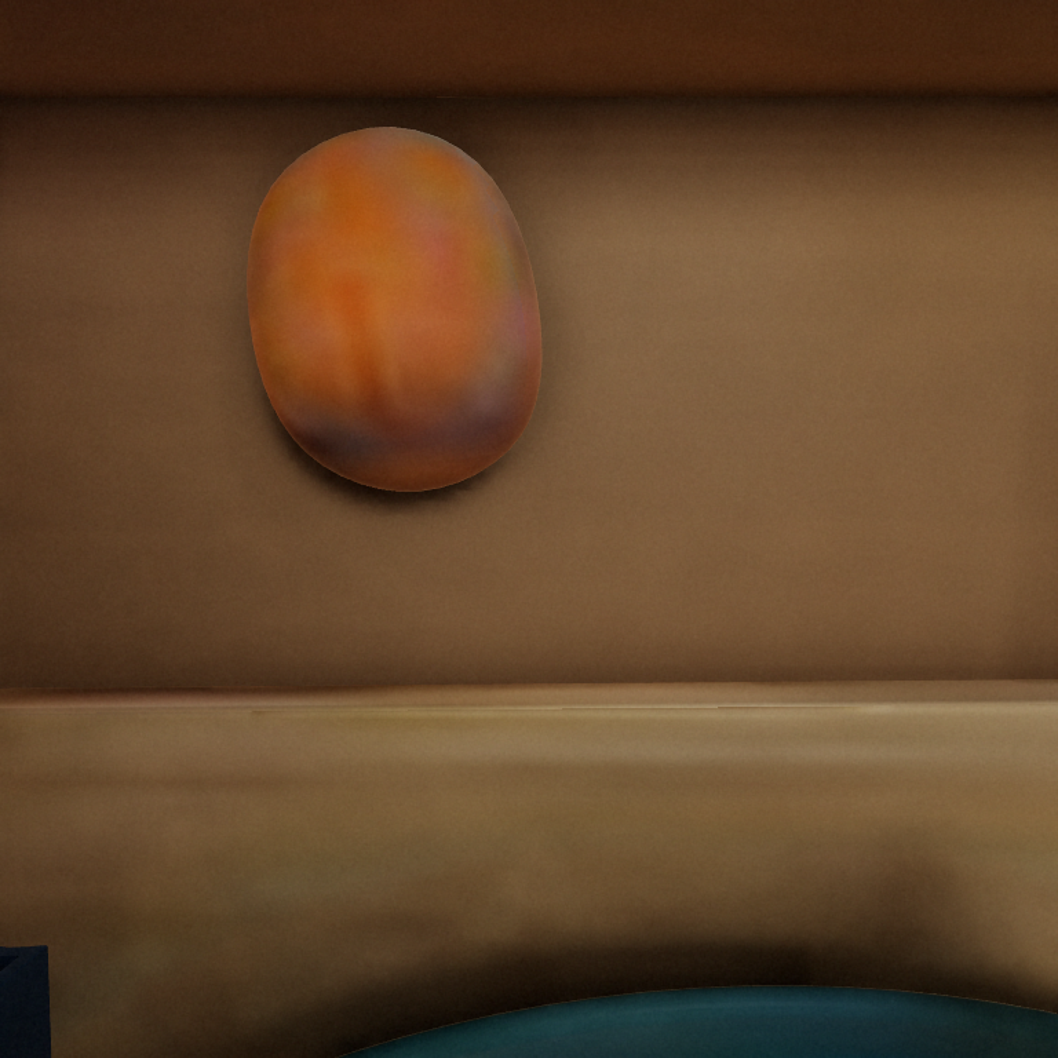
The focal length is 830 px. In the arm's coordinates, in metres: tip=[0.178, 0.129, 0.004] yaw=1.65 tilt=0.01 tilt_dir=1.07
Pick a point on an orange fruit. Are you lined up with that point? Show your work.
Orange fruit: at (376, 296)
Where the gripper would land: (583, 791)
Error right in the image: about -0.033 m
Error up in the image: about 0.067 m
Image right, in the arm's axes = (cos(yaw), sin(yaw)) = (cos(1.65), sin(1.65)) = (-0.079, 0.997)
Image up, in the arm's axes = (-sin(yaw), cos(yaw)) = (-0.997, -0.079)
Move = error right * image right + error up * image up = -0.033 * (-0.079, 0.997) + 0.067 * (-0.997, -0.079) = (-0.064, -0.038) m
Target = tip + move = (0.178, 0.129) + (-0.064, -0.038) = (0.114, 0.091) m
Length of the move = sqrt((-0.064)^2 + (-0.038)^2) = 0.074 m
Lined up (within 0.02 m)? 0.074 >= 0.02, so no
